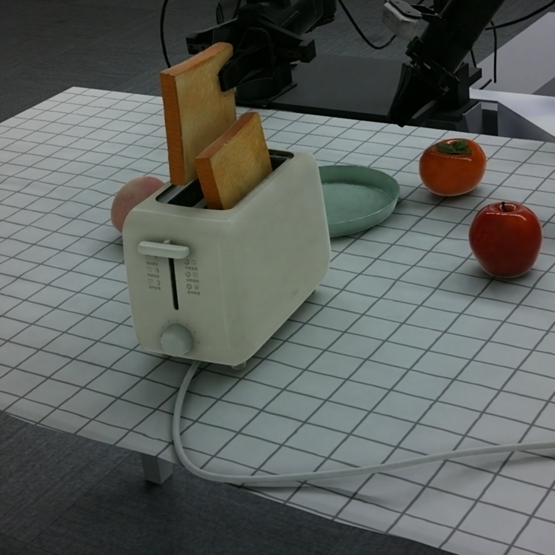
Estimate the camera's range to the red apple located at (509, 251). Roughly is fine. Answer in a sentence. It's roughly 1.3 meters from the lens.
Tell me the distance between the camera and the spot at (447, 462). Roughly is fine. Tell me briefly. Estimated at 1.1 meters.
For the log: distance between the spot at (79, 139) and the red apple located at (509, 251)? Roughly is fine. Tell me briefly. Somewhere around 0.8 meters.
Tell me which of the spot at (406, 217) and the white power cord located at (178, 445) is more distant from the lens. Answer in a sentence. It would be the spot at (406, 217).
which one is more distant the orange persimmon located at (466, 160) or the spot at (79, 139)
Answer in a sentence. I'd go with the spot at (79, 139).
